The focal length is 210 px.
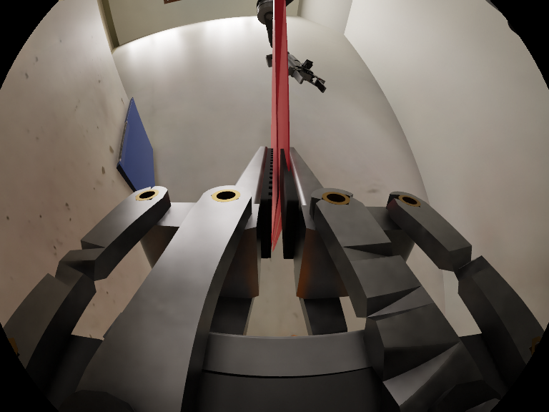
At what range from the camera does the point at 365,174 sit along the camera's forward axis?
725 millimetres

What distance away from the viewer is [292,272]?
533 millimetres

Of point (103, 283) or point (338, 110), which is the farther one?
point (338, 110)

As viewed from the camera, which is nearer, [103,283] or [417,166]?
[103,283]

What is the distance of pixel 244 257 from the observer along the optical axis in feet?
0.139

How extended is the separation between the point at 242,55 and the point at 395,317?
65.32 inches

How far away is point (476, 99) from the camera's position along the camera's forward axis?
39.2cm

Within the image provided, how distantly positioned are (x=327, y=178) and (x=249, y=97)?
575 millimetres

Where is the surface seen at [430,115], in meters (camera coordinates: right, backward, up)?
(0.703, -0.673, 0.407)

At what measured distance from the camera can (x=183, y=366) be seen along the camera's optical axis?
0.040ft

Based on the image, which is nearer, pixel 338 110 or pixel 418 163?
pixel 418 163

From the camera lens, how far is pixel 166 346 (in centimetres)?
1.4

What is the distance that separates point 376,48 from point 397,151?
42.30 inches

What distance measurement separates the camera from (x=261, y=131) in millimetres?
789

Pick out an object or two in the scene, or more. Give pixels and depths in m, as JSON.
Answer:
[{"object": "blue folder", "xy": [133, 164], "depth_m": 0.414}]

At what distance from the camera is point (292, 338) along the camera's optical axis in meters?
0.020

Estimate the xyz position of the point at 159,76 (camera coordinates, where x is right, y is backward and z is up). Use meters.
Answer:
(-0.783, -1.044, 0.880)

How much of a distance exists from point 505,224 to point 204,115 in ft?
3.875
